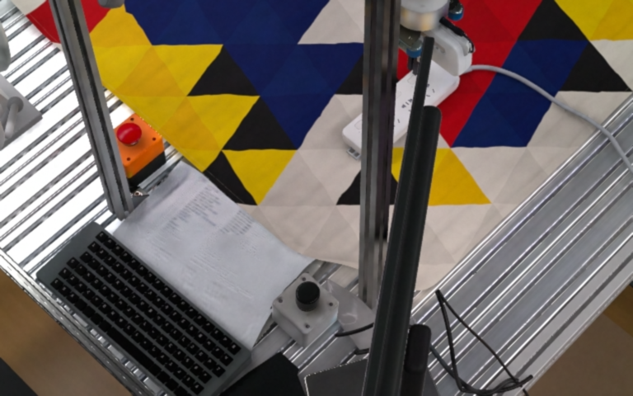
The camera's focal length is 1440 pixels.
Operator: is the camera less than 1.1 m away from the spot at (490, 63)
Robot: no
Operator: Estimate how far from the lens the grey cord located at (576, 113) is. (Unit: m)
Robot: 2.38
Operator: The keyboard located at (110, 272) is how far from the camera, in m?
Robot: 2.22
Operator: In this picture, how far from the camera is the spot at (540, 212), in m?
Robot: 2.30
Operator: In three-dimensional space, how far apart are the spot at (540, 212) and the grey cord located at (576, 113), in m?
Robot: 0.20
